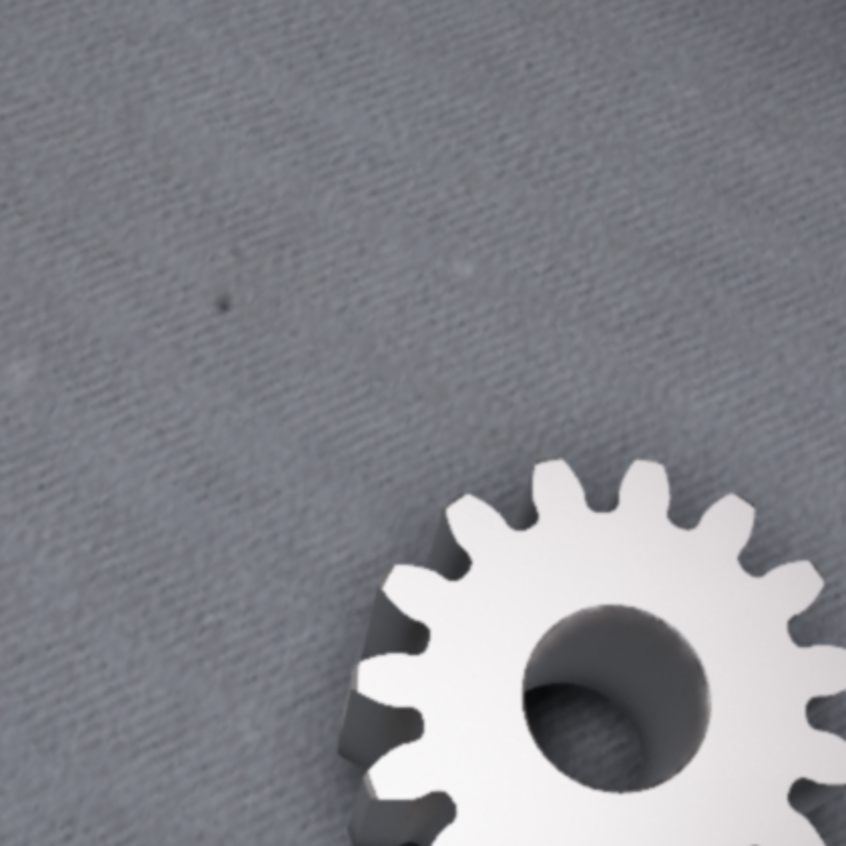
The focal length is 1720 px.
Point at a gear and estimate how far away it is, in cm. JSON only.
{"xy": [664, 597], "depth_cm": 14.2}
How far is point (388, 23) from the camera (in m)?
0.18
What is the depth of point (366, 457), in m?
0.17
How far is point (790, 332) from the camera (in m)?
0.18
